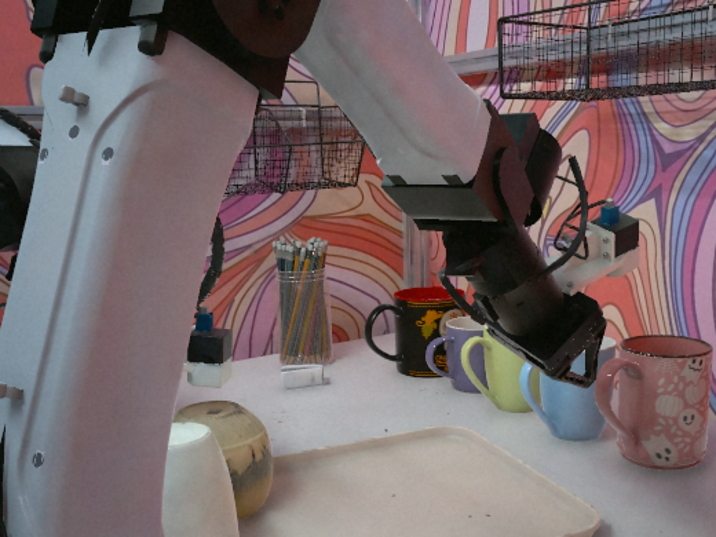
Question: Check whether the pink mug at pixel (645, 368) measures more than 2 inches from side to side. Write 1 for yes and 0 for no.
Answer: 1

Question: Who is nearer to the camera, the wire basket at pixel (347, 185) or the cream tray? Use a full sentence.
Answer: Between the wire basket at pixel (347, 185) and the cream tray, the one closer to the camera is the cream tray.

Question: How far off is the pink mug at pixel (645, 368) from whoever took this picture in inches? Use a full sentence.
Answer: The distance between the lens and the pink mug at pixel (645, 368) is 29 inches.

